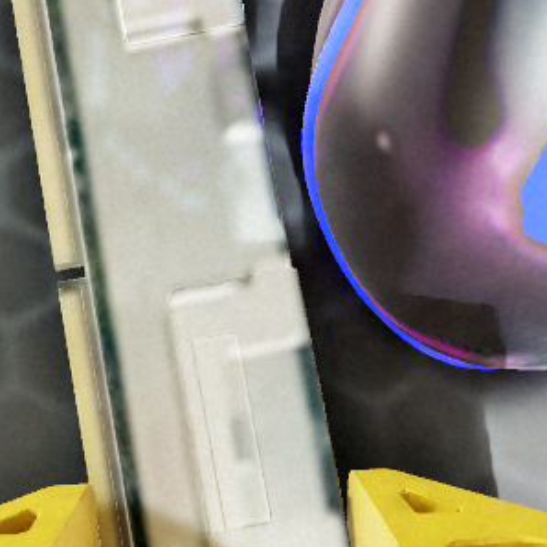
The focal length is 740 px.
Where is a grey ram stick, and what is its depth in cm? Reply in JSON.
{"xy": [182, 134], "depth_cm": 9.6}
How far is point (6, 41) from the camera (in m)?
0.106
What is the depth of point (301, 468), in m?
0.091
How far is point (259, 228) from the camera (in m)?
0.095
